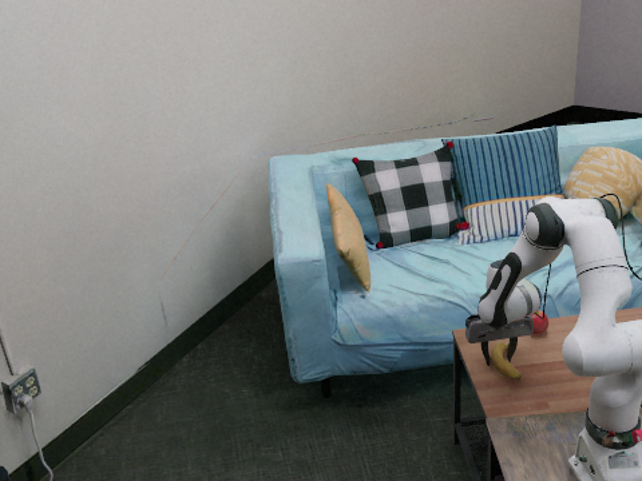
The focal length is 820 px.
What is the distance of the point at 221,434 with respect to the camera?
3.022 m

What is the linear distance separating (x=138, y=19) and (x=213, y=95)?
509 millimetres

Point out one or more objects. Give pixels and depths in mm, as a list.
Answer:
- yellow banana (512, 373): 2409 mm

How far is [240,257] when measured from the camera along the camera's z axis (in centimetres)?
366.1

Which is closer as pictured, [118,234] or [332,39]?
[118,234]

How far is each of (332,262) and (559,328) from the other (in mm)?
898

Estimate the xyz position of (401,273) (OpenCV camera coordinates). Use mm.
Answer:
(299, 121, 3014)

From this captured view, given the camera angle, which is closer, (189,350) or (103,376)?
(103,376)

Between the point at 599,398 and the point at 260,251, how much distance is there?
2.175 metres

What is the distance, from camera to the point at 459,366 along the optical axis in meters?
2.710

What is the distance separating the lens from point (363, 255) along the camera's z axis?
9.454 ft

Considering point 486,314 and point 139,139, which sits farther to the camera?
point 139,139

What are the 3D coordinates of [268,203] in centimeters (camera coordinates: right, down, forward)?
(-24.3, -16.9, 376.4)

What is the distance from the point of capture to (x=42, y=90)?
100.96 inches

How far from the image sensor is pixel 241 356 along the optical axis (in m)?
3.428

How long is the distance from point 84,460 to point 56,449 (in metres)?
0.107

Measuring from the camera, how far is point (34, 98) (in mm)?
2545

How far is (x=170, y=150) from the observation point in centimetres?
312.6
